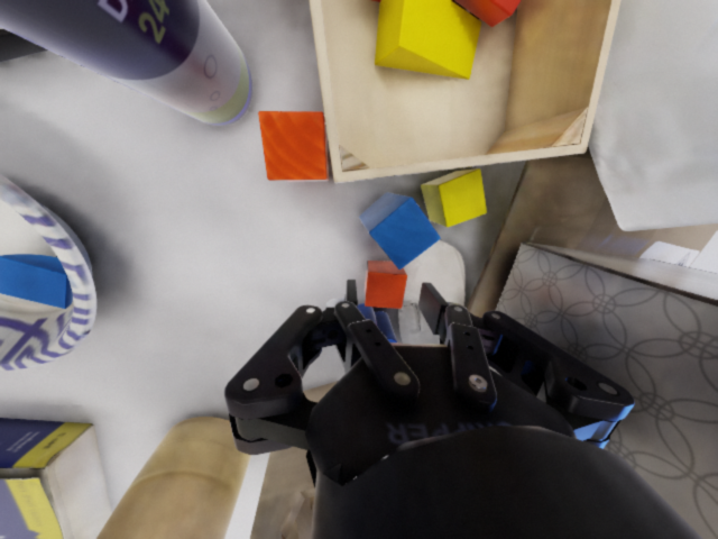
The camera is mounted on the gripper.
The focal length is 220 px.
the red block at (388,289) camera depth: 168mm
the yellow wedge at (436,28)-to-wooden open box at (421,122) depth gap: 29mm
depth of the surface at (528,140): 132mm
the yellow block at (453,206) range from camera: 150mm
the surface at (394,130) depth: 155mm
the surface at (165,518) or the surface at (249,103) farther away: the surface at (165,518)
